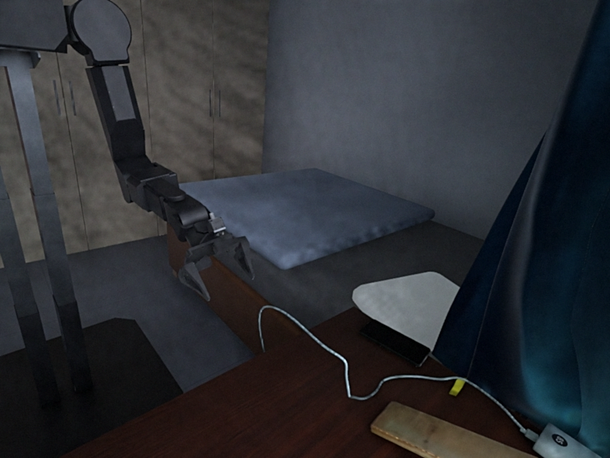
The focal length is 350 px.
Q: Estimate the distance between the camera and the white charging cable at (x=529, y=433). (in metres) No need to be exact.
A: about 0.6 m
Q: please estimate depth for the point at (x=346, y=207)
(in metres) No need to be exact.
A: about 2.0 m
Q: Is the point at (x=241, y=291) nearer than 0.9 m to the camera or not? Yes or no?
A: no
